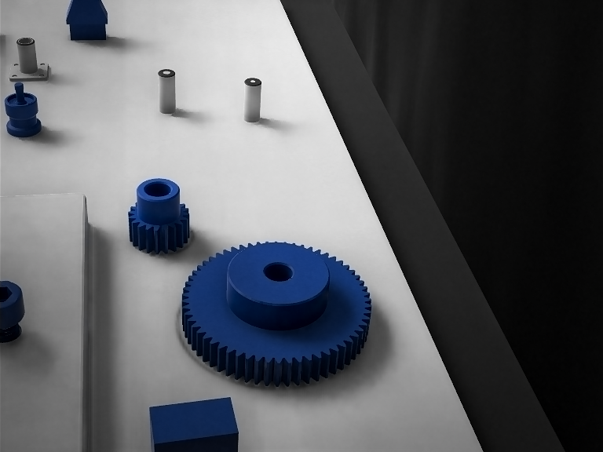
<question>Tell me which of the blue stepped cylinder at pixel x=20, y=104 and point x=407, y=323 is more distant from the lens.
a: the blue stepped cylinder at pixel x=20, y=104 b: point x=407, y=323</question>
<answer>a</answer>
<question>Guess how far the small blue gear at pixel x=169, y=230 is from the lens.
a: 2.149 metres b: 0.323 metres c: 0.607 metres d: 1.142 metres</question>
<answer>b</answer>
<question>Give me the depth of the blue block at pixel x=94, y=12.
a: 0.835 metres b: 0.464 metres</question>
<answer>b</answer>
